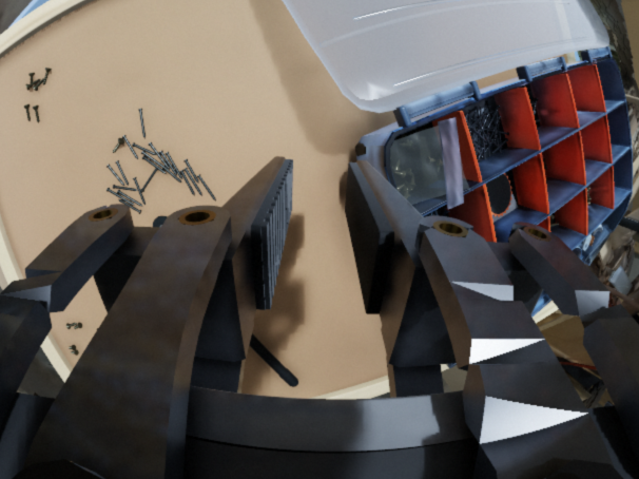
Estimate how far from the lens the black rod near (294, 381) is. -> 232 millimetres
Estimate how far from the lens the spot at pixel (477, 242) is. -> 40 millimetres
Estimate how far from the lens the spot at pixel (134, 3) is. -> 128 millimetres
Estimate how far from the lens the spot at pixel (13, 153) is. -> 135 millimetres
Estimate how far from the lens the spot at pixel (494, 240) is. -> 168 millimetres
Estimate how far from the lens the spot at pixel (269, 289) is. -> 61 millimetres
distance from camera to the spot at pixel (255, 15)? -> 151 millimetres
